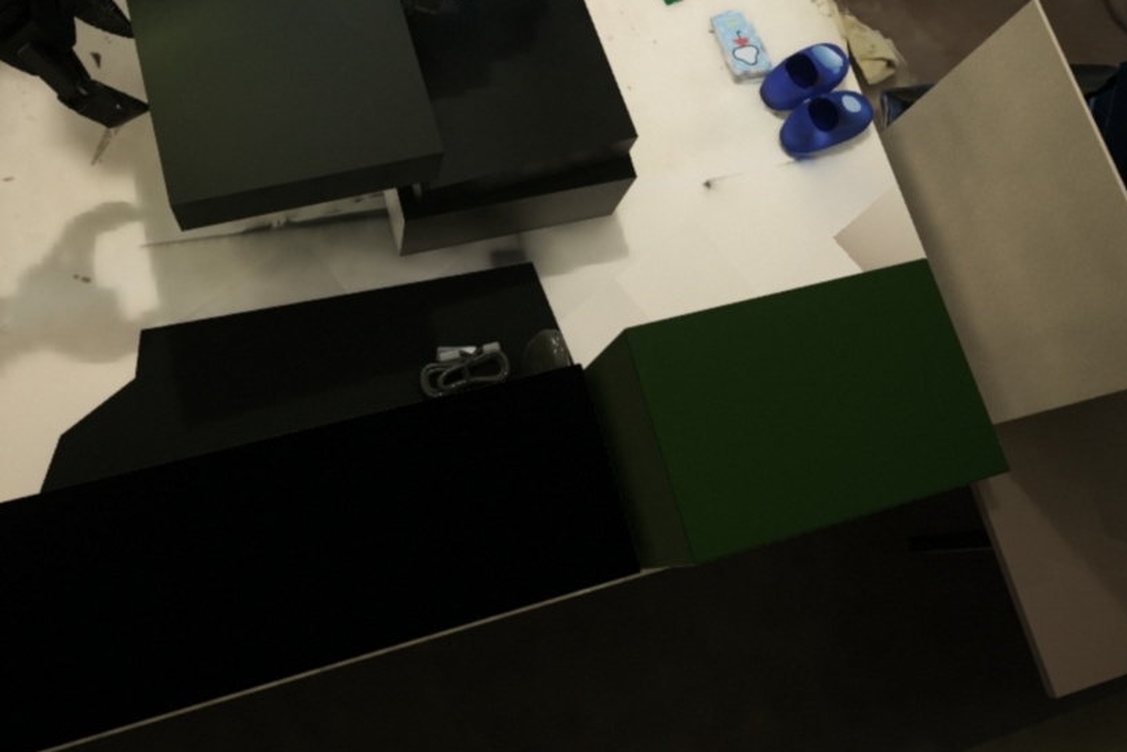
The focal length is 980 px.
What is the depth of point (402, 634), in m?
0.842
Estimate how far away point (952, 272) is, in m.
1.372
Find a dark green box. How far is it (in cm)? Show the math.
Location: (784, 429)
Edge pixels: (759, 296), (827, 525)
Apparent span = sqrt((827 - 759)^2 + (525 - 296)^2) = 239 px
Actual span: about 19.8 cm
Depth = focal length * actual span / apparent span = 980 * 19.8 / 239 = 81.2 cm
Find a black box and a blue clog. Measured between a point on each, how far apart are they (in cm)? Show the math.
Black box: pixel (279, 26), depth: about 100.1 cm
Blue clog: pixel (815, 71), depth: about 143.6 cm
Difference in the image plane: about 67.3 cm
Depth difference = 143.6 - 100.1 = 43.5 cm
Total distance = sqrt(difference in the image plane^2 + depth difference^2) = sqrt(67.3^2 + 43.5^2) = 80.1 cm
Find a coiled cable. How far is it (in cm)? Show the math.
Location: (450, 356)
Edge pixels: (421, 379), (507, 358)
Apparent span = sqrt((507 - 421)^2 + (379 - 358)^2) = 89 px
Actual span: about 11.0 cm
Depth = focal length * actual span / apparent span = 980 * 11.0 / 89 = 121.1 cm
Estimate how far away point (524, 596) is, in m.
0.868
